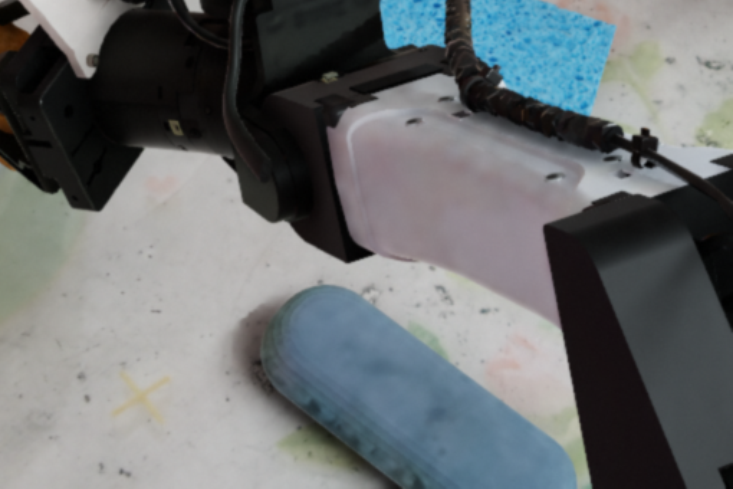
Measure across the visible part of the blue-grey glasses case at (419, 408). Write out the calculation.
True size ≈ 5.9 cm
Opposite edges: (376, 467), (452, 364)
Size in the image = √((452 - 376)² + (467 - 364)²) = 128 px
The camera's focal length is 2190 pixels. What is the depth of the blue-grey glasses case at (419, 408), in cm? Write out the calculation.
Distance = focal length · true size / size in the image = 2190 · 5.9 / 128 = 100.9 cm
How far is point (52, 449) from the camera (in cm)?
100.3
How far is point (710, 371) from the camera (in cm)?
56.0
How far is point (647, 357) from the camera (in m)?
0.557
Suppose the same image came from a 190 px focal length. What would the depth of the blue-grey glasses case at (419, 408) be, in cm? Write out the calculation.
Distance = focal length · true size / size in the image = 190 · 5.9 / 128 = 8.8 cm
